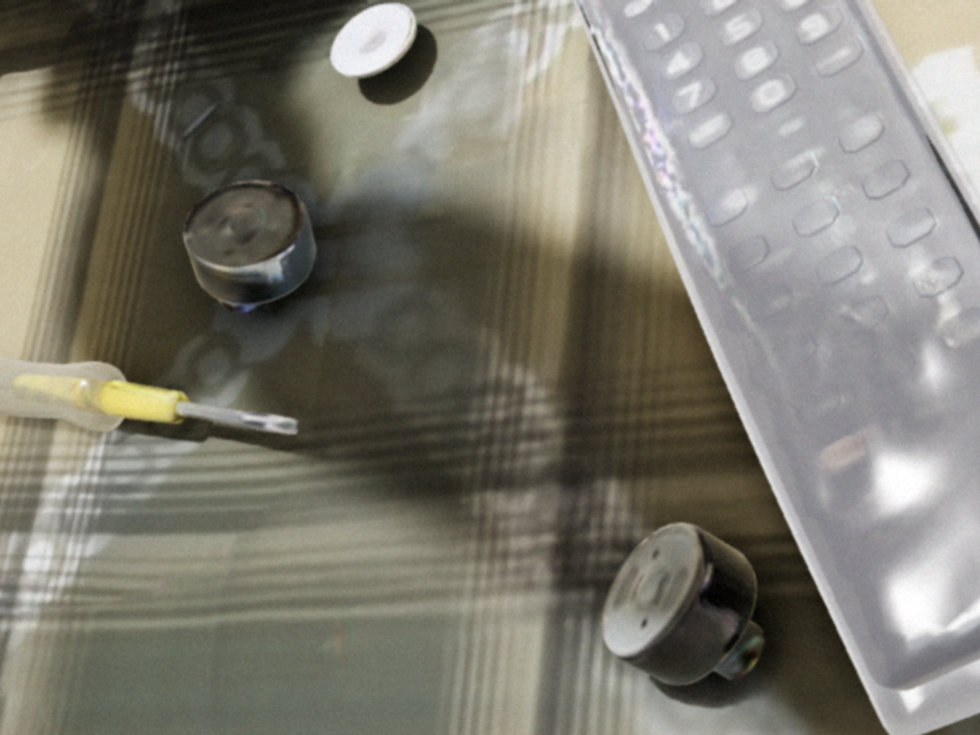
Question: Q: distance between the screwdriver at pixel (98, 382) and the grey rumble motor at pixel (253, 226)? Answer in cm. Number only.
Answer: 5.0

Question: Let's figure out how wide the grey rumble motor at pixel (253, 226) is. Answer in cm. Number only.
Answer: 2.6

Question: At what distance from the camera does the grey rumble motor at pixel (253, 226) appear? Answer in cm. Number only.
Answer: 34.5

